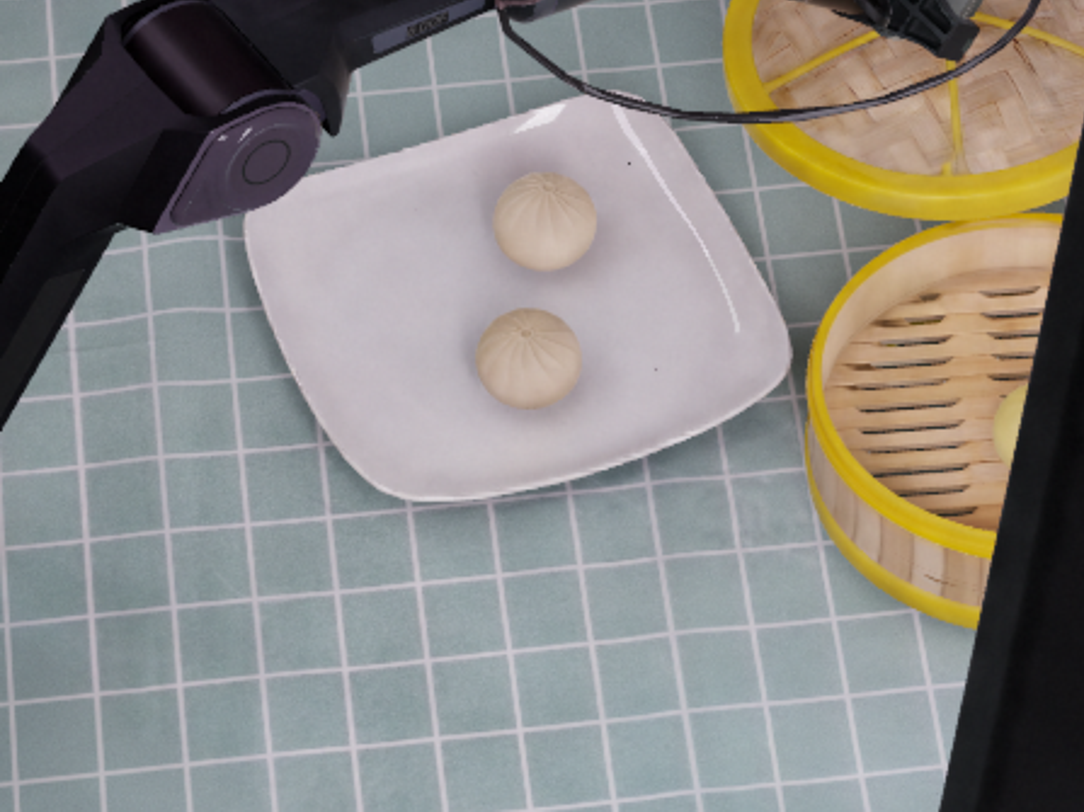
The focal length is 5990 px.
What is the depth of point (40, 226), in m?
2.623
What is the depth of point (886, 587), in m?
2.872
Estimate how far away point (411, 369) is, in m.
2.963
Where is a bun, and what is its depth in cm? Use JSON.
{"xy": [537, 357], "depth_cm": 292.3}
